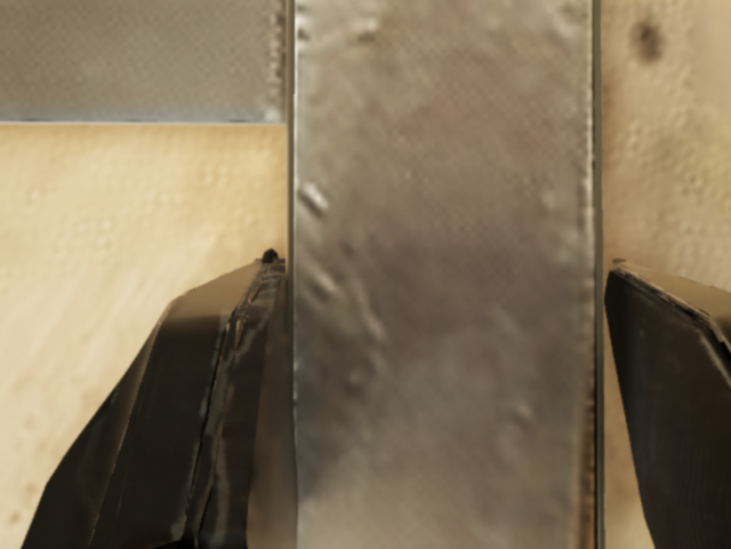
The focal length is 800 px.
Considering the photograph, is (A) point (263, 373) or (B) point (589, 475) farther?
(B) point (589, 475)

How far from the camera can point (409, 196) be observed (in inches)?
3.65

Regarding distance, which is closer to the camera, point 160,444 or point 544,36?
point 160,444

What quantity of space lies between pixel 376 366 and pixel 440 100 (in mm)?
32

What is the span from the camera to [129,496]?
0.06 metres

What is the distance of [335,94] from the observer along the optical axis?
93 millimetres

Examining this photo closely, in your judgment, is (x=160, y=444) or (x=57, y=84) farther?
(x=57, y=84)

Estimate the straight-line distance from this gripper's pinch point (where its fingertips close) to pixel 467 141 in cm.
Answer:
2.0

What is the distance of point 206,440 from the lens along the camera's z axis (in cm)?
6.2

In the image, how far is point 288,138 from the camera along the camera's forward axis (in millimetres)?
93

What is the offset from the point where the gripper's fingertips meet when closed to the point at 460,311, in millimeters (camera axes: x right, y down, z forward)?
(1, 4, -13)

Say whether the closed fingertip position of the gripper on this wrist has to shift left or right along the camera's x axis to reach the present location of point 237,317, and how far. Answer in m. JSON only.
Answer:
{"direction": "left", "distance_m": 0.023}

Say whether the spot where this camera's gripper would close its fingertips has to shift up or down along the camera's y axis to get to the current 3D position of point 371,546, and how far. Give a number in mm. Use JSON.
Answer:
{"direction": "down", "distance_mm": 31}

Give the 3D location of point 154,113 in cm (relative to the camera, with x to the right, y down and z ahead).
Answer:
(-2.6, -2.0, 9.9)

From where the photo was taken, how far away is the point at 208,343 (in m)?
0.07

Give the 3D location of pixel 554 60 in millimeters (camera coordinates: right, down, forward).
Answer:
(22, -25, 93)

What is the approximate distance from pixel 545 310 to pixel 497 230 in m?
0.01

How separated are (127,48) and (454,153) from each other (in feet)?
0.14

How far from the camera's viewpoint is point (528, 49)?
93 millimetres

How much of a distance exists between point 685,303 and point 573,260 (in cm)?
1.6

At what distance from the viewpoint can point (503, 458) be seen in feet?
0.30

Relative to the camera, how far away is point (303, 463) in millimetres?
92

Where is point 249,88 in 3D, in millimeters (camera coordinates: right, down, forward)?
(-14, -23, 99)

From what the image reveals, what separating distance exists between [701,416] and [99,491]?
0.05 m
